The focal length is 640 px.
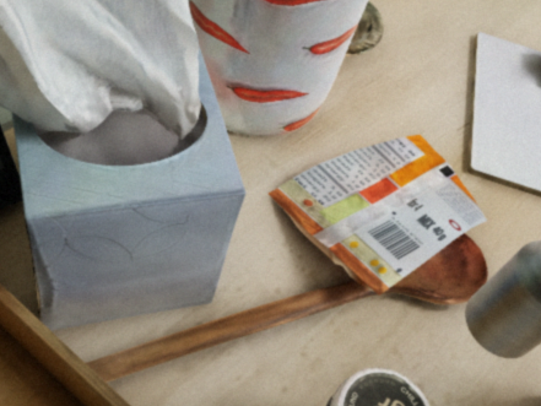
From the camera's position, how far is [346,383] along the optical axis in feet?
1.10

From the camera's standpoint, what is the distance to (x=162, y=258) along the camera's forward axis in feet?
1.20

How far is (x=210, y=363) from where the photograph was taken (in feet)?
1.36

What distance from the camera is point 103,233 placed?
1.074 feet

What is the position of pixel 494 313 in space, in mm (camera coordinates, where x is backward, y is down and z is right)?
(-222, 38, 77)

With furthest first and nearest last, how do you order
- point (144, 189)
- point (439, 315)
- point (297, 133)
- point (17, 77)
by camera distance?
point (297, 133), point (439, 315), point (144, 189), point (17, 77)

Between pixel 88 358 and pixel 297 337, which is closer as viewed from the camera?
pixel 88 358

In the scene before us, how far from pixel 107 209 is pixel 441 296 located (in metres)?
0.27

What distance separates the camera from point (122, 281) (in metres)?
0.37

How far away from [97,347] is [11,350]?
51mm

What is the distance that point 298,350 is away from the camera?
17.13 inches

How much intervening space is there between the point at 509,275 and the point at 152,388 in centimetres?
25.5

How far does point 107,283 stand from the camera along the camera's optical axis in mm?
372

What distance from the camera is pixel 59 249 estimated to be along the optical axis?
328mm

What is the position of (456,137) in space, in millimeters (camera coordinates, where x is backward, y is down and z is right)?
(-591, -59, 170)

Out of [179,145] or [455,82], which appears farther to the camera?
[455,82]

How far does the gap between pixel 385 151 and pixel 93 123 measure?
0.26 metres
